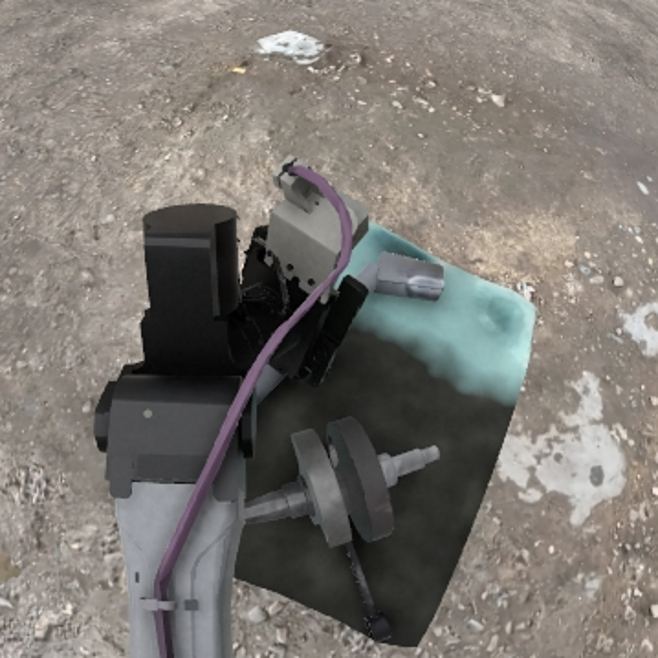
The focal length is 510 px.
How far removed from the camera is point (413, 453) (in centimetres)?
38.9

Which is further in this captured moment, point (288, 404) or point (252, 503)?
point (288, 404)

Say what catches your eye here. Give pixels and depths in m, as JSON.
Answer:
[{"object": "grey crankshaft", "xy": [325, 503], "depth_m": 0.327}]

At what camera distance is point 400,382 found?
480 mm

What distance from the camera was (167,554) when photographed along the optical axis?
20.6 cm

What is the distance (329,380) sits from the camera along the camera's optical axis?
1.560 feet

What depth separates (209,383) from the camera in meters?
0.257

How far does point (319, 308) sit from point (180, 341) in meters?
0.119

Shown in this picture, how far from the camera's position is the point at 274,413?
1.493ft

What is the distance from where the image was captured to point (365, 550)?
40.1 centimetres

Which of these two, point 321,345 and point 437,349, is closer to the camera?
point 321,345

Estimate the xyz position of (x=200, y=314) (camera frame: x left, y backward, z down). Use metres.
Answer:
(0.070, -0.272, -0.008)

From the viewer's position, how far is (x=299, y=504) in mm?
359

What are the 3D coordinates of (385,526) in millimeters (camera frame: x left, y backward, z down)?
(-41, -344, 141)

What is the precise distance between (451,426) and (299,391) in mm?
146

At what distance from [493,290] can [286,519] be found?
0.326 metres

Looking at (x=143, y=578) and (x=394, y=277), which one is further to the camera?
(x=394, y=277)

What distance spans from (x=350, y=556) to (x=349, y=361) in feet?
0.605
